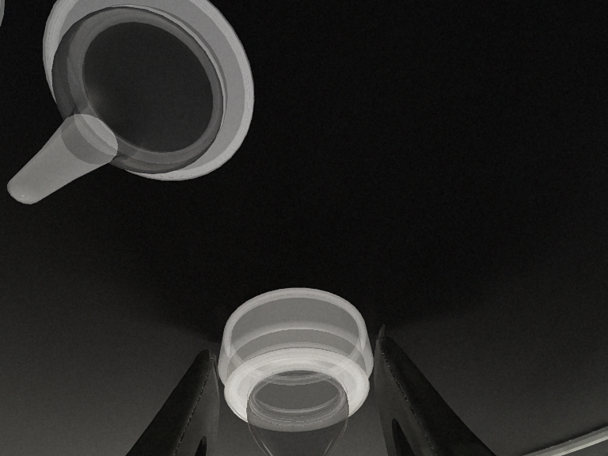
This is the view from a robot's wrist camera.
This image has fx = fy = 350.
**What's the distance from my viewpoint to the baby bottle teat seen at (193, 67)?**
The distance from the camera to the baby bottle teat seen at (193, 67) is 52 mm.

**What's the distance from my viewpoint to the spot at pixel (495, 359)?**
The distance from the camera to the spot at pixel (495, 359) is 119 mm.

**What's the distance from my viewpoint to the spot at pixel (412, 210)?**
The distance from the camera to the spot at pixel (412, 210) is 82 mm.

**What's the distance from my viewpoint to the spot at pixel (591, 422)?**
The distance from the camera to the spot at pixel (591, 422) is 148 mm.

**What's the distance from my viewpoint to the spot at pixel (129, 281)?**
The distance from the camera to the spot at pixel (129, 281) is 90 mm.

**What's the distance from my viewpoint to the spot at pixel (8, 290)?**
The distance from the camera to the spot at pixel (8, 290) is 90 mm.

